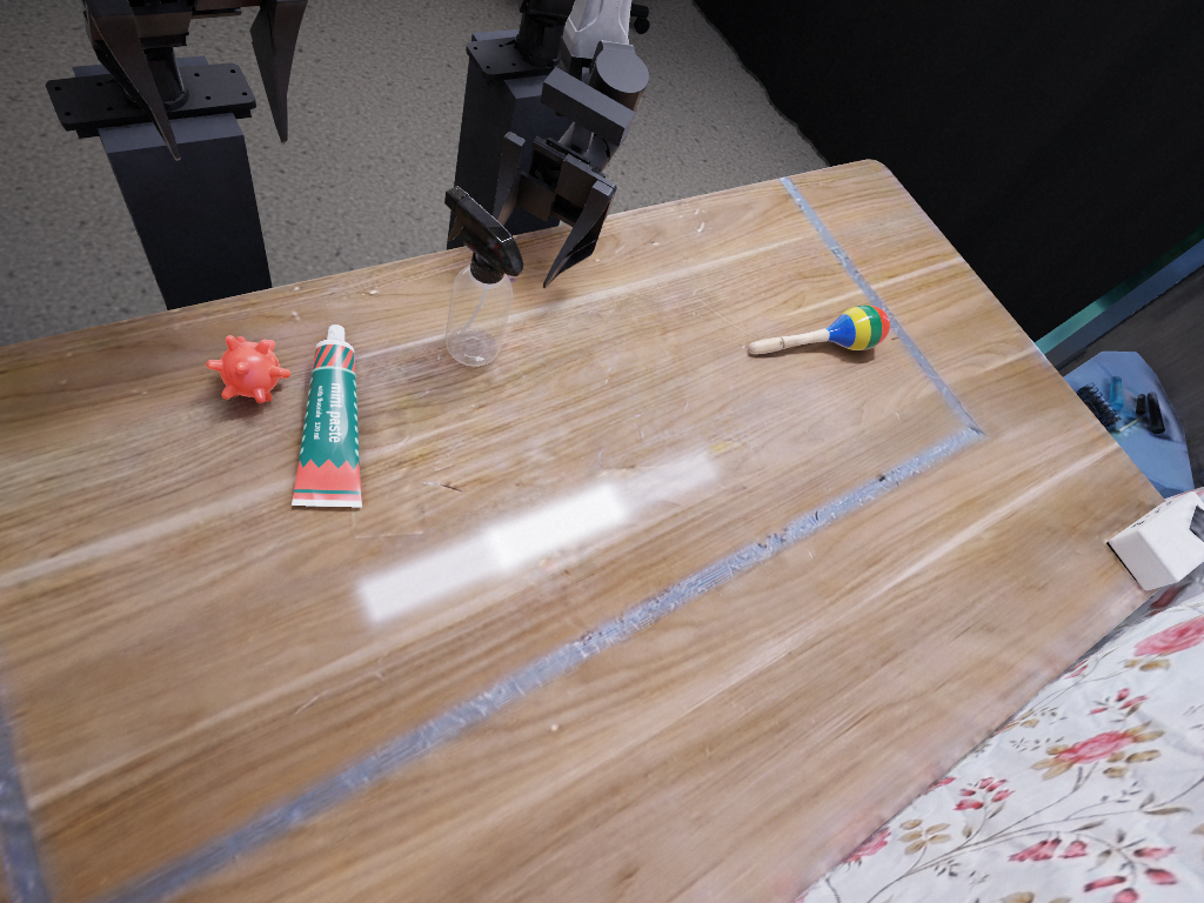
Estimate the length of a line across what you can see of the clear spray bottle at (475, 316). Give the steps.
Real size ≈ 5.8 cm
Edge pixels: (449, 310), (506, 324)
Size in pixels = √((506 − 449)² + (324 − 310)²) = 59 px
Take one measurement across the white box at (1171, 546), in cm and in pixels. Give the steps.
Real size ≈ 9.6 cm
Edge pixels: (1147, 512), (1189, 572)
Size in pixels = √((1189 − 1147)² + (572 − 512)²) = 73 px
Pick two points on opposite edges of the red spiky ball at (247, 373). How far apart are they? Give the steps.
Real size ≈ 4.9 cm
Edge pixels: (245, 395), (251, 342)
Size in pixels = √((251 − 245)² + (395 − 342)²) = 53 px
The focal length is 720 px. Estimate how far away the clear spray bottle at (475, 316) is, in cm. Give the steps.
Distance = focal length × real size / size in pixels = 720 × 5.8 / 59 = 70.8 cm
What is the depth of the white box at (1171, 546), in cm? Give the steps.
Distance = focal length × real size / size in pixels = 720 × 9.6 / 73 = 94.7 cm
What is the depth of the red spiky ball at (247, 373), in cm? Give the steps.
Distance = focal length × real size / size in pixels = 720 × 4.9 / 53 = 66.6 cm
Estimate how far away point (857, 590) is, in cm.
77.0
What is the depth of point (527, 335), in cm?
80.8
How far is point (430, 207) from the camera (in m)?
2.013
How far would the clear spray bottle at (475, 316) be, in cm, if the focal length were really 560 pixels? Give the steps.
Distance = focal length × real size / size in pixels = 560 × 5.8 / 59 = 55.1 cm
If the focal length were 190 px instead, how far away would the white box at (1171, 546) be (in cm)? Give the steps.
Distance = focal length × real size / size in pixels = 190 × 9.6 / 73 = 25.0 cm
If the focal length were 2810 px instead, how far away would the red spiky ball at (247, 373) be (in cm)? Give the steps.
Distance = focal length × real size / size in pixels = 2810 × 4.9 / 53 = 259.8 cm
